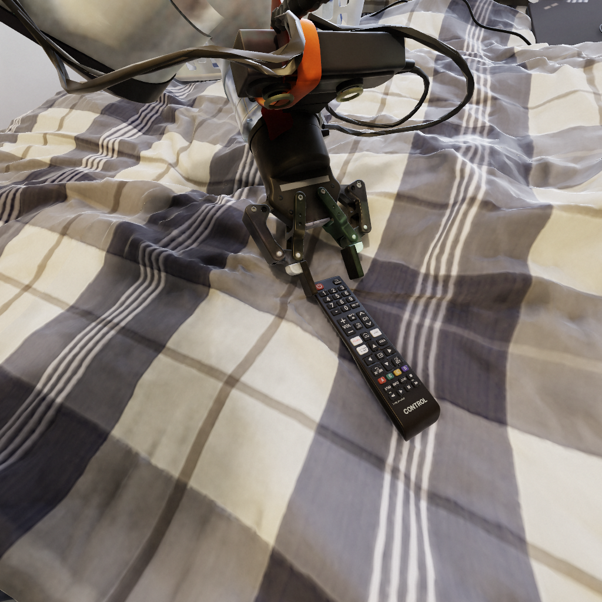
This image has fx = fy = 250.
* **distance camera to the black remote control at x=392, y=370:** 22.2 centimeters.
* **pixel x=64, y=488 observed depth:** 19.4 centimeters.
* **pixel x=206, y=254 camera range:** 30.2 centimeters.
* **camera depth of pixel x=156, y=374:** 22.6 centimeters.
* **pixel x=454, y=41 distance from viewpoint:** 56.4 centimeters.
